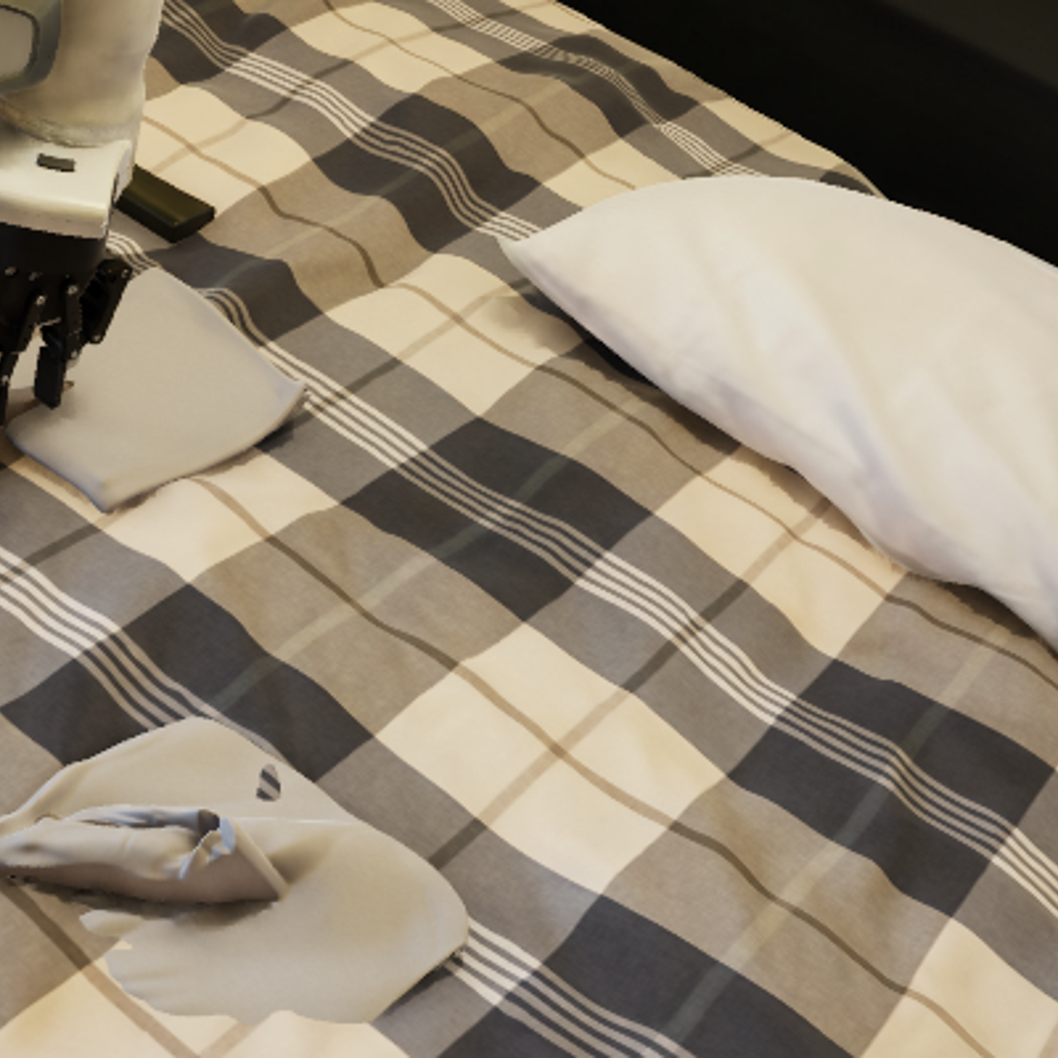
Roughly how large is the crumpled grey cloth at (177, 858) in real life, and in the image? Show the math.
Physical span ~ 21.0 cm
Edges: (55, 775), (390, 1004)
Span in pixels = sqrt((390 - 55)**2 + (1004 - 775)**2) = 406 px
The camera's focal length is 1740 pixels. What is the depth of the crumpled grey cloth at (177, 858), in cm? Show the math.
Distance from the camera = focal length * physical span / span in pixels = 1740 * 21.0 / 406 = 90.0 cm
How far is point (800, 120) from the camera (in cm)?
234.0
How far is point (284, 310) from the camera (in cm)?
131.9
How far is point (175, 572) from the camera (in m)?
1.059
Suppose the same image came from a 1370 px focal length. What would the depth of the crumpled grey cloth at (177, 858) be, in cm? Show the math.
Distance from the camera = focal length * physical span / span in pixels = 1370 * 21.0 / 406 = 70.9 cm
